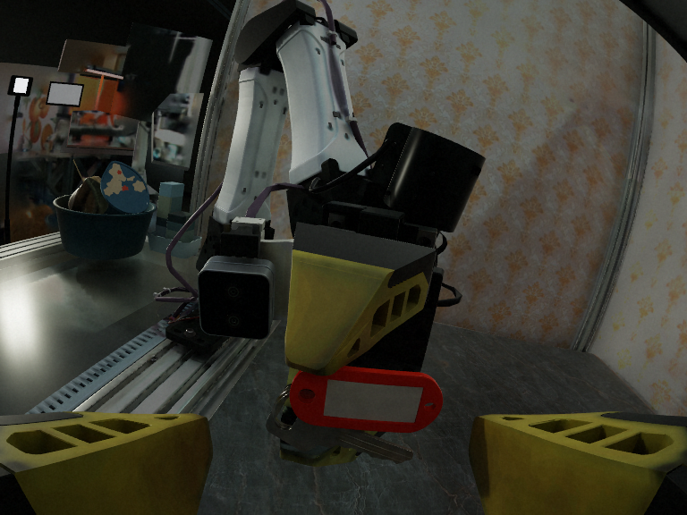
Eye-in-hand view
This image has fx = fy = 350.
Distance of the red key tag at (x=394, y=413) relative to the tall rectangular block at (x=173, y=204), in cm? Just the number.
74.1

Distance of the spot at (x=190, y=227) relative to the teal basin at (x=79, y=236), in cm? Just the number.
25.7

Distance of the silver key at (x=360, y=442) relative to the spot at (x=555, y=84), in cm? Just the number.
83.1

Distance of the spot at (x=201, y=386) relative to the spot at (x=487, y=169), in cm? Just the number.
66.1

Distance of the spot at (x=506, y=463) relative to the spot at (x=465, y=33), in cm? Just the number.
81.8

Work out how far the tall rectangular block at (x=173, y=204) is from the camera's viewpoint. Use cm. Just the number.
70.5

